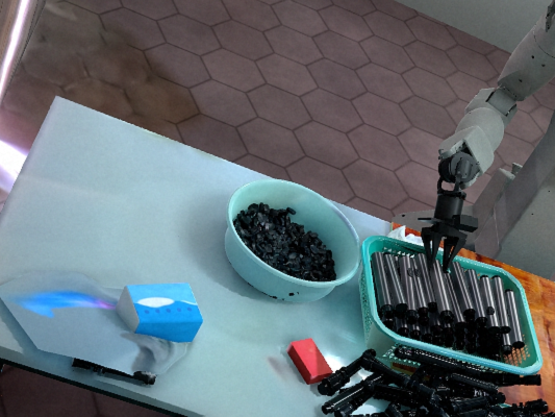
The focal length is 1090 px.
Prompt: Please report the distance between the lens and the blue tissue pack located at <144, 305>. Answer in a sentence.
Response: The blue tissue pack located at <144, 305> sits 200 cm from the camera.

Prompt: What's the camera depth reading for the translucent plastic packaging located at <86, 319>? Answer in a sentence.
Response: The estimated depth of the translucent plastic packaging located at <86, 319> from the camera is 198 cm.

Prompt: For this image, is the camera closer to the surface at <501, 232> or not, when compared with the light green bowl located at <244, 263>?
Response: no

Prompt: Give me the range from the camera to the surface at <282, 211>. Answer in a sentence.
Response: The distance between the lens and the surface at <282, 211> is 240 cm.

Prompt: What's the 3D distance the light green bowl located at <244, 263> to the surface at <470, 349>? Answer in a sentence.
Response: The vector from the light green bowl located at <244, 263> to the surface at <470, 349> has a length of 53 cm.

Prompt: For this image, is the surface at <167, 352> less than 90 cm away from the camera?
Response: no

Prompt: Camera distance of the surface at <404, 335>? Tell me briefly.
Response: The depth of the surface at <404, 335> is 225 cm.

Prompt: Can you tell me whether the surface at <470, 349> or the surface at <132, 302> is closer to the camera? Answer in a sentence.
Response: Of the surface at <470, 349> and the surface at <132, 302>, the lower depth value goes to the surface at <132, 302>.

